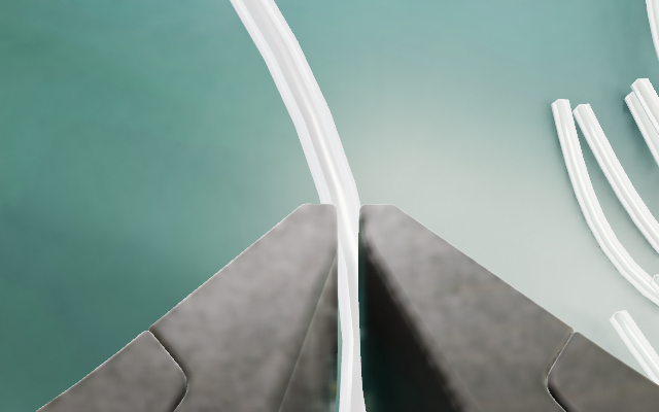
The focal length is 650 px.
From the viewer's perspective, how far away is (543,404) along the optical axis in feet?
0.114

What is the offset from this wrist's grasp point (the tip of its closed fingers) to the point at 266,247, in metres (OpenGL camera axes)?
(-0.007, 0.001, 0.019)

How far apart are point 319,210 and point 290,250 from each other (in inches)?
0.52

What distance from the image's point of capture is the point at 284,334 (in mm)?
43

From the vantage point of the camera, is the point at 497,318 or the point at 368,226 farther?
the point at 368,226

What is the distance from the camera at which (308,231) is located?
64 mm

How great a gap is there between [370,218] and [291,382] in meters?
0.031

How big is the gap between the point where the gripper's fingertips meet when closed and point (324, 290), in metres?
0.026

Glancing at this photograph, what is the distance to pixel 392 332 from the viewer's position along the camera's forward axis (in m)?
0.051

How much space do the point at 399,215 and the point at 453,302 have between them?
22mm

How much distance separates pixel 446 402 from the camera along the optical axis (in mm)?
38

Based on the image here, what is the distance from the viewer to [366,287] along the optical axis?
6.3 centimetres

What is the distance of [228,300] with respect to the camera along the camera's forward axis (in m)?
0.048

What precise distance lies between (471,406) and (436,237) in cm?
2.9

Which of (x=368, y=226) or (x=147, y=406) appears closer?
(x=147, y=406)

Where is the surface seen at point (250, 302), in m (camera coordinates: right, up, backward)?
(-0.006, -0.007, -0.047)

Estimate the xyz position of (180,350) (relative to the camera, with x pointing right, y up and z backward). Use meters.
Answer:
(-0.009, -0.009, -0.040)

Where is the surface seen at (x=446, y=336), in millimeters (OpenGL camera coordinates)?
(8, -9, -42)

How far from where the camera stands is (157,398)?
0.116ft

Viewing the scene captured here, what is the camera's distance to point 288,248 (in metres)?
0.059

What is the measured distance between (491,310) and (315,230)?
0.075ft
